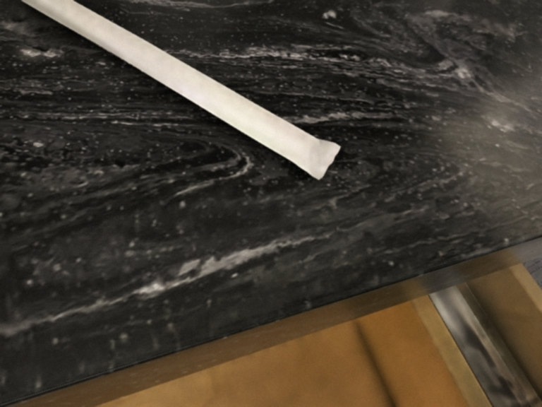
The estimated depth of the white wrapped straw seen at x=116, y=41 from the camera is 20.3 centimetres.
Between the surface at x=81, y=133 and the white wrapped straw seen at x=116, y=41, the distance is 5.5 centimetres.
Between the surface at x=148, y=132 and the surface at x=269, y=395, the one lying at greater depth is the surface at x=269, y=395.
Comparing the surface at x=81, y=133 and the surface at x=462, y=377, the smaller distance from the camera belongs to the surface at x=81, y=133.
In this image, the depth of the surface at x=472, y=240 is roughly 17.8 centimetres.
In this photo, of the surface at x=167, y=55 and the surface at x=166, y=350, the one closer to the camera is the surface at x=166, y=350.
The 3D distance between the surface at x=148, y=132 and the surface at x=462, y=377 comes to 20.1 centimetres.
